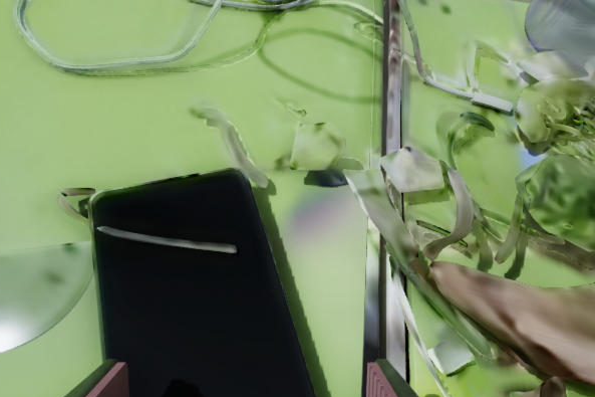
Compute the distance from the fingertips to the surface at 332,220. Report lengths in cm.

9.4 cm.

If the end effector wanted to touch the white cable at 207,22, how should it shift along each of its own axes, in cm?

Left by 3.3 cm, then up by 17.0 cm, then forward by 11.2 cm.

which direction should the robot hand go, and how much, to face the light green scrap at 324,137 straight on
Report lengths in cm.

Right by 3.6 cm, then up by 9.5 cm.

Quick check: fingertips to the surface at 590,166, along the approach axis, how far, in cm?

6.9 cm.

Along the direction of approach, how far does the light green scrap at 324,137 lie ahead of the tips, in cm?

7.0 cm.

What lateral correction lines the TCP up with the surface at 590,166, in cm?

Right by 17.8 cm.

